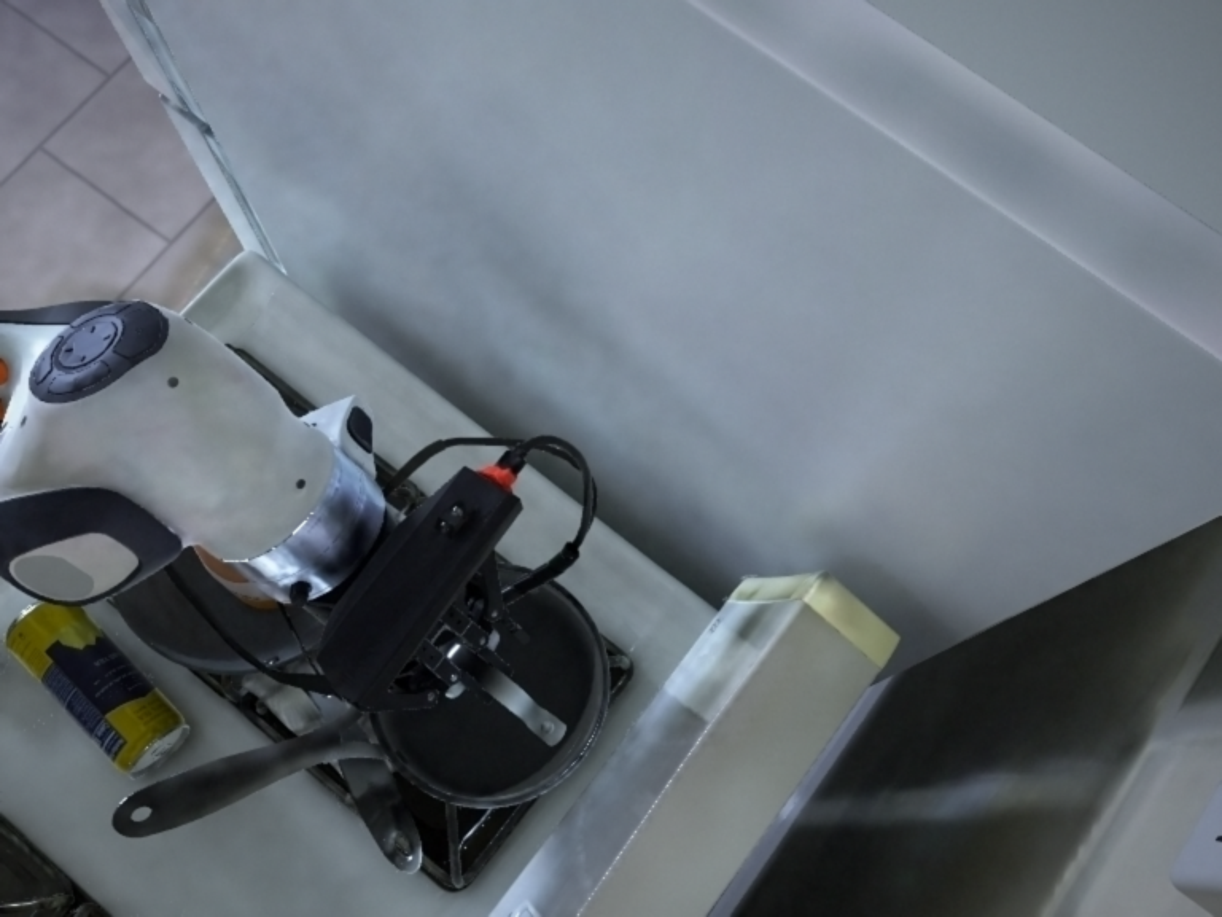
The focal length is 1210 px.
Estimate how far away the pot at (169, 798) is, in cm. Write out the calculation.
Physical size ≈ 14.9 cm
Opposite edges: (113, 814), (342, 741)
Size in the image = √((342 − 113)² + (814 − 741)²) = 240 px
Distance = focal length × physical size ÷ size in the image = 1210 × 14.9 ÷ 240 = 75.1 cm
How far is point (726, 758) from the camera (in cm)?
68.2
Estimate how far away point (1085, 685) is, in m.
0.896
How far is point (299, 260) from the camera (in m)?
1.109
